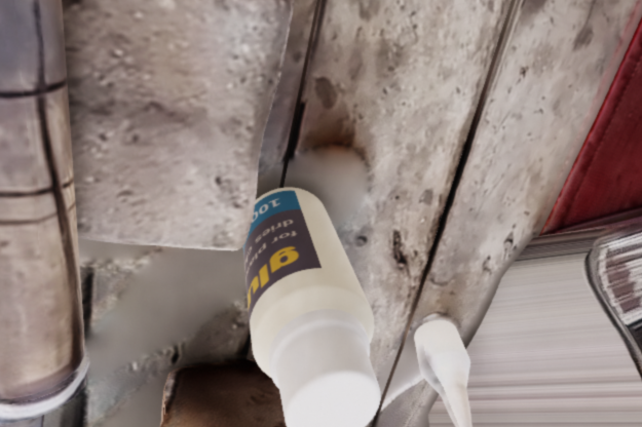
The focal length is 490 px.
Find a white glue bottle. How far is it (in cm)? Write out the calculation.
Location: (284, 270)
Edge pixels: (246, 292), (347, 257)
Size in the image = √((347 - 246)² + (292 - 257)²) = 107 px
True size ≈ 4.5 cm
Distance = focal length · true size / size in the image = 490 · 4.5 / 107 = 20.6 cm
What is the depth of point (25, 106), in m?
0.13
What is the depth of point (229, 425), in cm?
26.0
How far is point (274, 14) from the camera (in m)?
0.17
